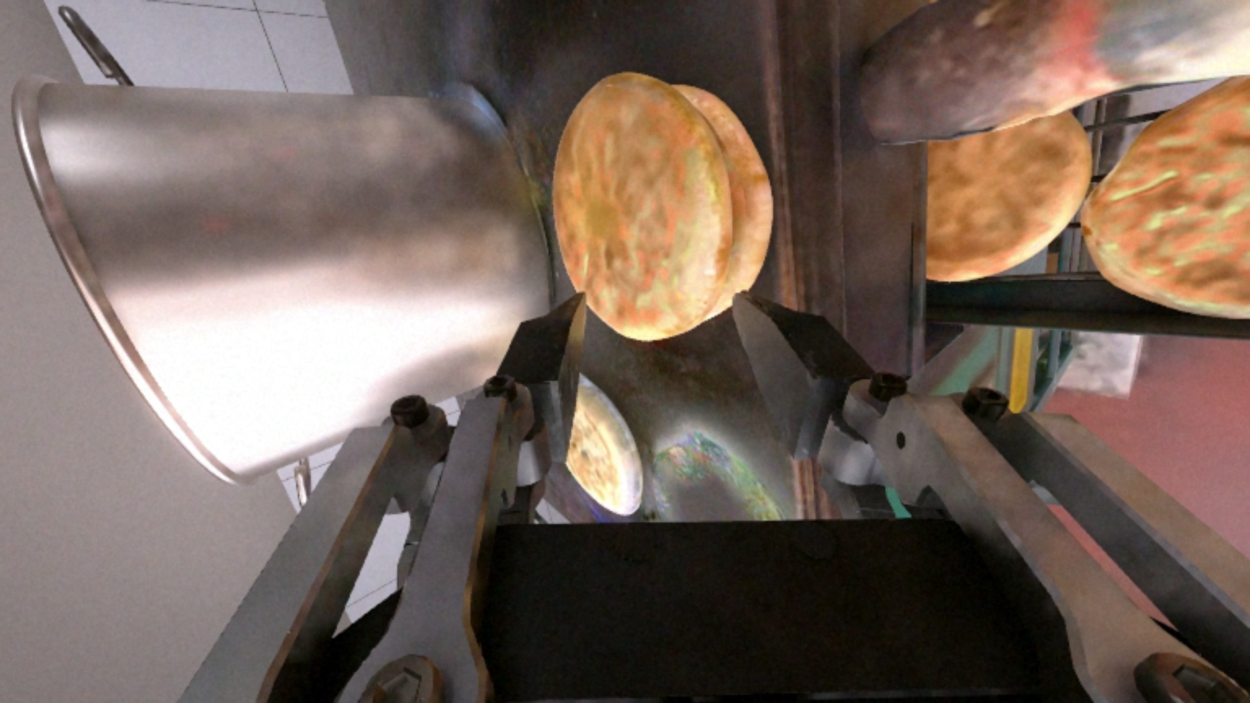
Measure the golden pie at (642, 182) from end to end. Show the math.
Physical span ≈ 11.1 cm
Opposite edges: (642, 74), (642, 340)
Apparent span = 340 − 74 = 266 px
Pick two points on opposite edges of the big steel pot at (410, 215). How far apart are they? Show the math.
Physical span ≈ 23.7 cm
Opposite edges: (91, 317), (416, 97)
Apparent span = √((416 − 91)² + (317 − 97)²) = 392 px
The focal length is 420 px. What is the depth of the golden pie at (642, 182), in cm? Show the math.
Depth = focal length × physical span ÷ apparent span = 420 × 11.1 ÷ 266 = 17.5 cm
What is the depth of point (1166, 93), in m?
0.614
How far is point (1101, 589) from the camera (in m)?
0.034
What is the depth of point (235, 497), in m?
1.432
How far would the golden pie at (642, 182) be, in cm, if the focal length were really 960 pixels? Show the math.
Depth = focal length × physical span ÷ apparent span = 960 × 11.1 ÷ 266 = 40.1 cm
